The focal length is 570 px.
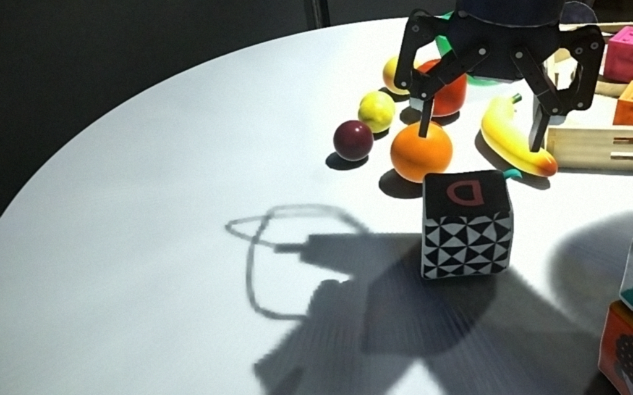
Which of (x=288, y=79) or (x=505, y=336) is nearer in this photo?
(x=505, y=336)

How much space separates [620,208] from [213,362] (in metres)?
0.434

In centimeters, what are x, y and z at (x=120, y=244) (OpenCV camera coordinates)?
(-23.0, 5.5, 66.5)

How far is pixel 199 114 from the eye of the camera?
2.958 ft

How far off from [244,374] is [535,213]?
0.340 metres

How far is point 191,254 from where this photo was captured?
63.1 cm

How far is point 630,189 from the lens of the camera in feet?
1.991

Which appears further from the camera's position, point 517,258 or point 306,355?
point 517,258

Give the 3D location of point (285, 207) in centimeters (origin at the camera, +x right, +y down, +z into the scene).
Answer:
(-3.7, 1.1, 67.4)

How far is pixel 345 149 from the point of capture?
2.305 feet

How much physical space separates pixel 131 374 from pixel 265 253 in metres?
0.181

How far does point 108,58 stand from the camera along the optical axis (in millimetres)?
1122

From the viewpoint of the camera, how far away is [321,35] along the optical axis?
3.576ft

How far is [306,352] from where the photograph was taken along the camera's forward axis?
50.0cm

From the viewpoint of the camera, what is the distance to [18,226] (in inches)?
28.63

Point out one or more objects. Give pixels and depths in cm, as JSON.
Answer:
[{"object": "yellow fruit", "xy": [377, 107], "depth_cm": 74.4}, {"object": "dark purple plum", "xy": [361, 136], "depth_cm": 69.7}, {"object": "yellow banana", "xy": [502, 118], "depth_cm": 68.3}]

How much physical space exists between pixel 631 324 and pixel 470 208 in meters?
0.157

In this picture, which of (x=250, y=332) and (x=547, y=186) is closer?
(x=250, y=332)
